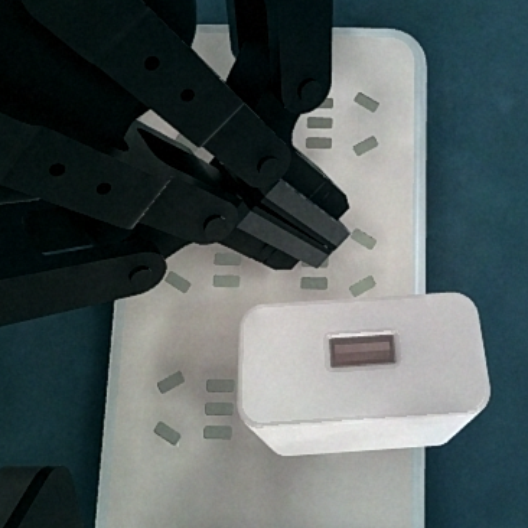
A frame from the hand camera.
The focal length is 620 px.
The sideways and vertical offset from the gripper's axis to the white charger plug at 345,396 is 0.3 cm left and 1.3 cm down.
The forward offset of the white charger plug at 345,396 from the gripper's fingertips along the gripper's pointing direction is 3.7 cm.
